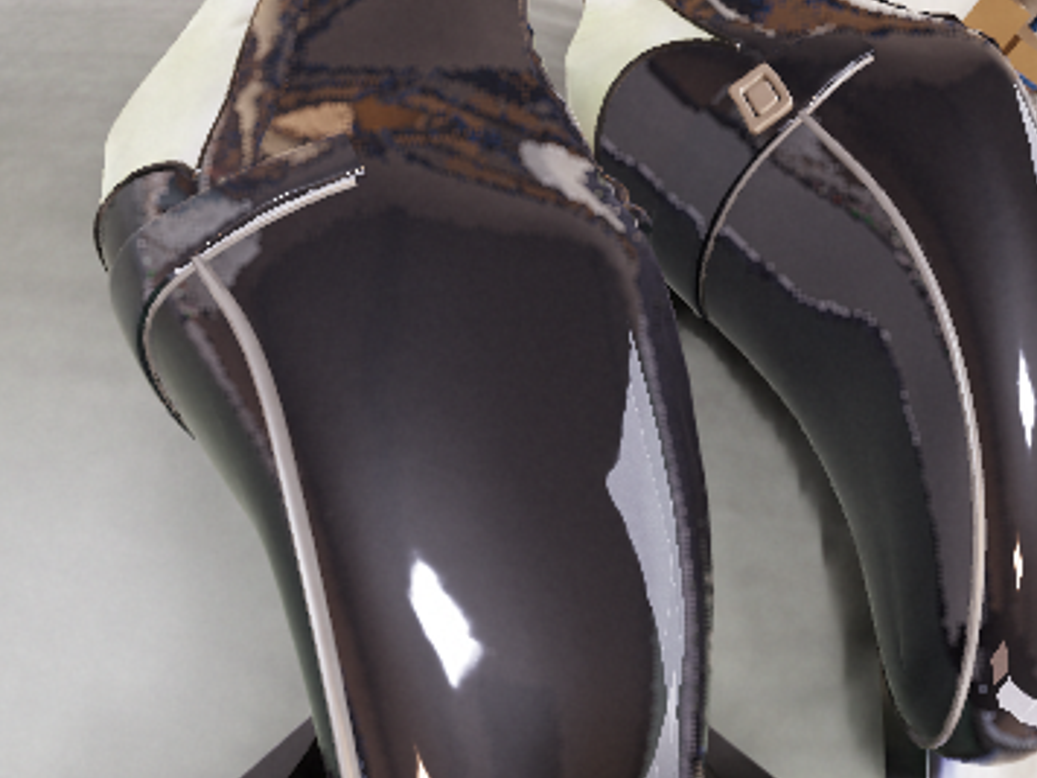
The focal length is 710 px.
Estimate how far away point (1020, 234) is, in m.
0.094
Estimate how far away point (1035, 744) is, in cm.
8.8
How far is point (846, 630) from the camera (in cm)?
16.3
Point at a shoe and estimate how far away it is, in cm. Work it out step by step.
Position in the image: (260, 263)
Endpoints: (268, 557), (692, 401)
Size in pixels = sqrt((692 - 268)**2 + (557 - 401)**2) = 452 px
True size ~ 4.9 cm
Distance from the camera = focal length * true size / size in pixels = 710 * 4.9 / 452 = 7.7 cm
